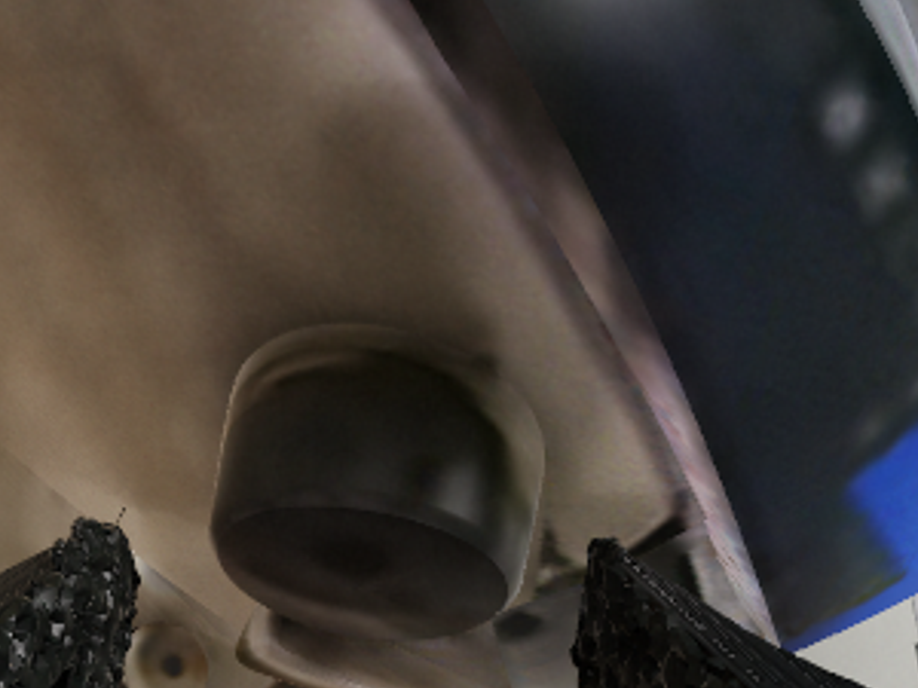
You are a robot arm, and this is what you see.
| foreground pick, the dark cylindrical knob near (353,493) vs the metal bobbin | the dark cylindrical knob |
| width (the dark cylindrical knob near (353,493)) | 5 cm |
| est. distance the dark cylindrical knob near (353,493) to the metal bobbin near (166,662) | 11 cm |
